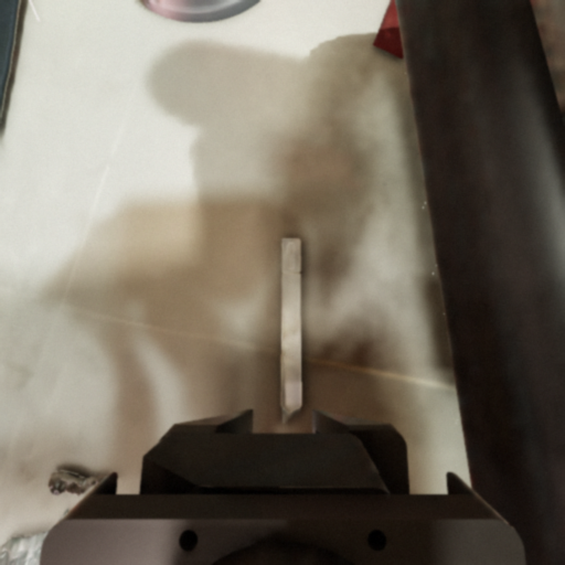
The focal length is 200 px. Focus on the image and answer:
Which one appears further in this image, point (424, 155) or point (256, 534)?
point (424, 155)

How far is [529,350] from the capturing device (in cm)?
9.2

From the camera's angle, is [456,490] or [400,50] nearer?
[456,490]

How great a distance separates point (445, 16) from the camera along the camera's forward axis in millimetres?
124

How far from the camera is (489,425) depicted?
0.108m

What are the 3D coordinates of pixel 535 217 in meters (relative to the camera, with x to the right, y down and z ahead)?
(0.115, -0.029, 0.093)

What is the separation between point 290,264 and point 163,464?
0.524 feet

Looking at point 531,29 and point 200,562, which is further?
point 531,29

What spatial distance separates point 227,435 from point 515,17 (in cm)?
23.4

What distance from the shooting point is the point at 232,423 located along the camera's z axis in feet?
0.300

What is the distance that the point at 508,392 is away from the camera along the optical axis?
9.8cm

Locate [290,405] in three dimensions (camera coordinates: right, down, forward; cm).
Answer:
(0.7, 10.9, 18.1)

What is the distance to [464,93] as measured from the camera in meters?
0.115

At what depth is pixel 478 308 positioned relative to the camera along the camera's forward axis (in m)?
0.111

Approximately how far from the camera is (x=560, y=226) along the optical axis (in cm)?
8.9

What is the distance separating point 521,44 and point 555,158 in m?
0.063
